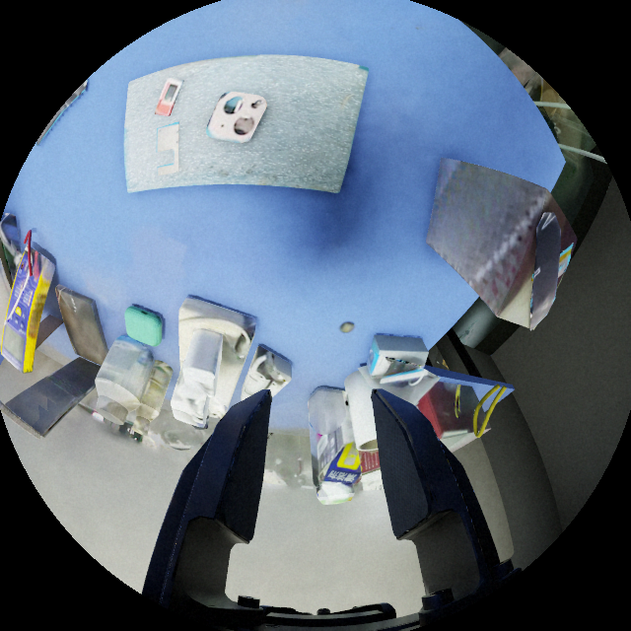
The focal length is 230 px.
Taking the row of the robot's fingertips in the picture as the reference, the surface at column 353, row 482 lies below it.
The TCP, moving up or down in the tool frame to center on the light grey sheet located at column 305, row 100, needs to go 15 centimetres up.
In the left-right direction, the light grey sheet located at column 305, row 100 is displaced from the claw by 1 centimetre left.
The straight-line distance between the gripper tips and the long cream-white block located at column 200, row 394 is 14 centimetres.
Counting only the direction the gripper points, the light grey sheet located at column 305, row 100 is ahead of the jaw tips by 9 centimetres.
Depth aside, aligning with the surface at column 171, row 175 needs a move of 11 centimetres left and 11 centimetres up.
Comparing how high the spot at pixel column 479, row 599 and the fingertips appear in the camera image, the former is lower.
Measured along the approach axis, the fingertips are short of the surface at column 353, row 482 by 6 centimetres.
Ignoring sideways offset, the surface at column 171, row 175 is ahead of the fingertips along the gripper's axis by 9 centimetres.
